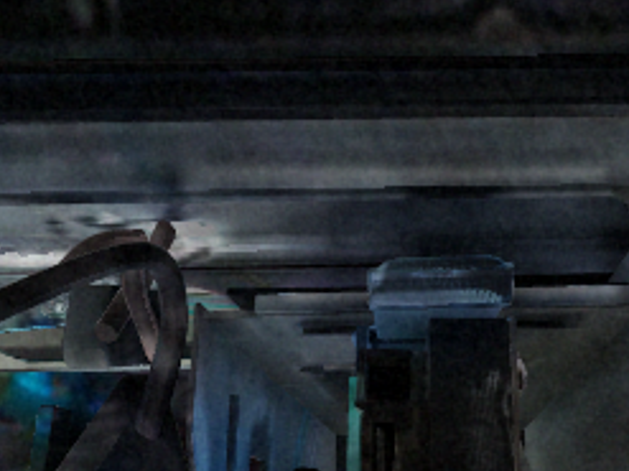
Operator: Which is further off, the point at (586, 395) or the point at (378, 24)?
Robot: the point at (586, 395)
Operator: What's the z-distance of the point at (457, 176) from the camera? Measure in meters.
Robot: about 0.09 meters
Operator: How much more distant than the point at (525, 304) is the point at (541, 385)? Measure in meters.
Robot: about 0.05 meters
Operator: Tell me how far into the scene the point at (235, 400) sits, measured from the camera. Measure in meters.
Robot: about 0.12 meters
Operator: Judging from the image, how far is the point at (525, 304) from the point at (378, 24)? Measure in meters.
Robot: about 0.04 meters
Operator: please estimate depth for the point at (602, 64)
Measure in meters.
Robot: about 0.09 meters
